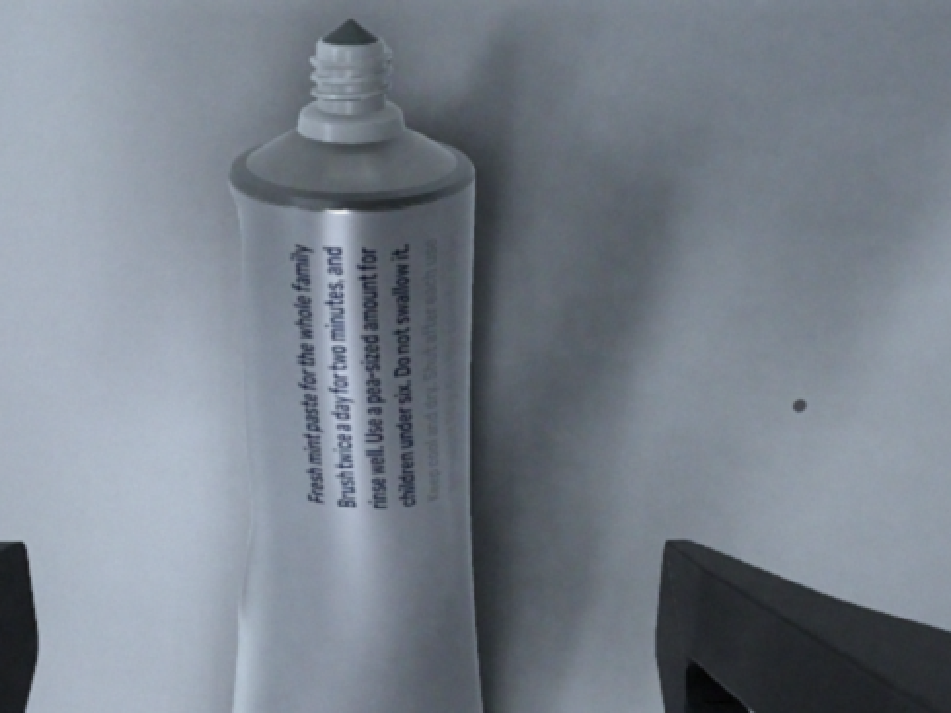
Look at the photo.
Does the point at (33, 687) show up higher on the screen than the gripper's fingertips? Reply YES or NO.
NO
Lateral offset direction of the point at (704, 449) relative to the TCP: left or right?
right
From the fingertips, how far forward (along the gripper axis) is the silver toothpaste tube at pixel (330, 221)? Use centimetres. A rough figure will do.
approx. 4cm
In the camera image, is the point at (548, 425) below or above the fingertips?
above
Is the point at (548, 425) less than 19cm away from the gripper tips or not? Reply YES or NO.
YES
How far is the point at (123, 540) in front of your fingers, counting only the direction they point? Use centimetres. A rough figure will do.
approx. 7cm
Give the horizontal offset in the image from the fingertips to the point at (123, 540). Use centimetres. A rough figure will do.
4cm left
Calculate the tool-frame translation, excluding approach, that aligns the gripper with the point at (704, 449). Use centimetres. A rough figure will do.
6cm right, 2cm down
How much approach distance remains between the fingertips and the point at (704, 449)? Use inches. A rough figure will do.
approx. 3in
